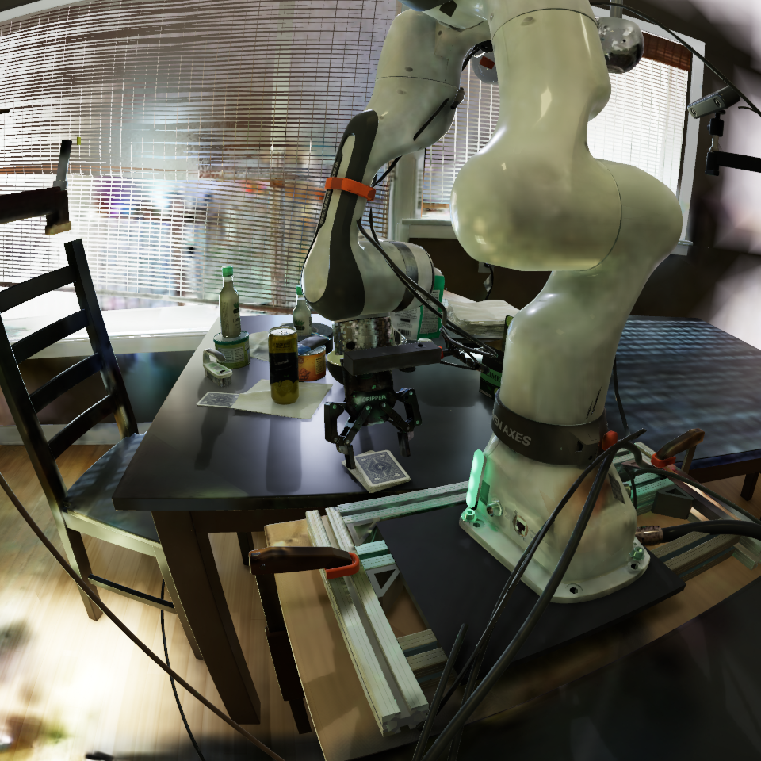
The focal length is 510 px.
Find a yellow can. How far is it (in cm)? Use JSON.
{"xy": [282, 357], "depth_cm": 91.9}
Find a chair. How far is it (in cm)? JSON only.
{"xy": [79, 505], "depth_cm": 100.4}
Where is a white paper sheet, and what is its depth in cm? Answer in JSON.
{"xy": [298, 410], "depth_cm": 94.4}
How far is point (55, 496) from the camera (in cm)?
97.8
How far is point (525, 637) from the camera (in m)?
0.346
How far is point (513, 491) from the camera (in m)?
0.496
